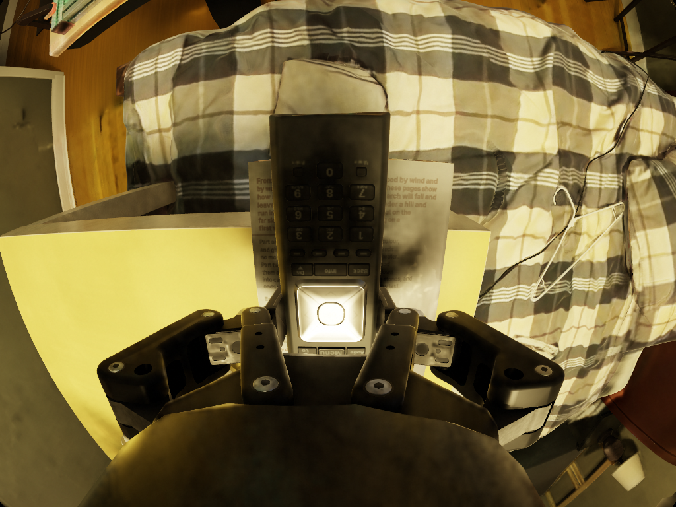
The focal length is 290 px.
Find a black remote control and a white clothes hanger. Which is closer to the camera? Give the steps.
Black remote control: pixel (350, 166), depth ≈ 11.6 cm
White clothes hanger: pixel (574, 220), depth ≈ 57.3 cm
Depths: 11.6 < 57.3
Answer: black remote control
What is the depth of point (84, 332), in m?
0.220
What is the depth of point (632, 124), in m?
0.464
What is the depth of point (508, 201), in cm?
58.2
